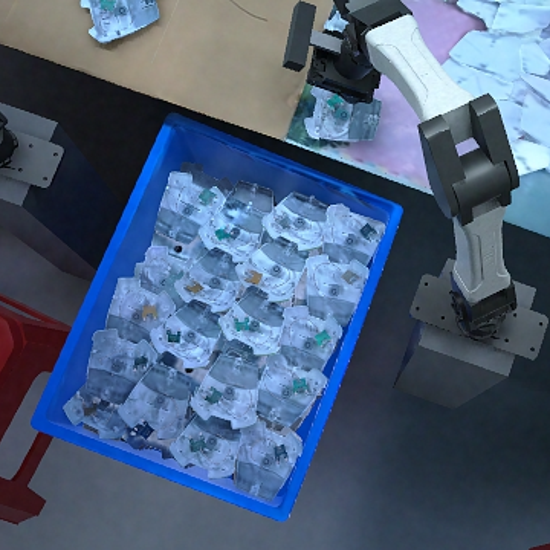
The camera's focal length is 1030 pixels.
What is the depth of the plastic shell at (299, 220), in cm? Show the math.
Actual size ~ 9.2 cm
Opposite edges: (273, 209), (325, 231)
Apparent size = sqrt((325 - 273)**2 + (231 - 209)**2) = 56 px
Distance = focal length * actual size / apparent size = 1030 * 9.2 / 56 = 169.2 cm
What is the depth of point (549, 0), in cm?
162.9
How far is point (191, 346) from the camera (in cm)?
164.4
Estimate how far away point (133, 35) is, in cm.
159.1
